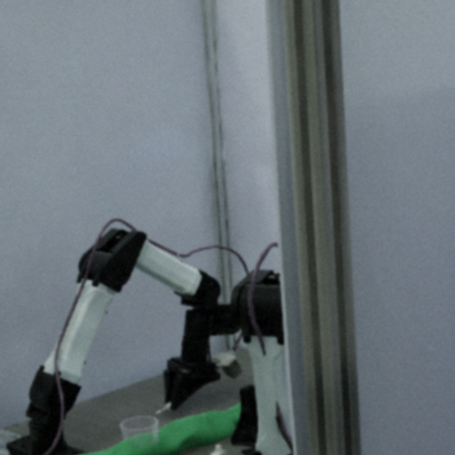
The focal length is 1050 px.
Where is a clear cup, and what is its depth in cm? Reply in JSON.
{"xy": [139, 437], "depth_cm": 193.7}
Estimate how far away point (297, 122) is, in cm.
102.1
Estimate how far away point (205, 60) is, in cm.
260.0
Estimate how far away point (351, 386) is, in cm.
107.6
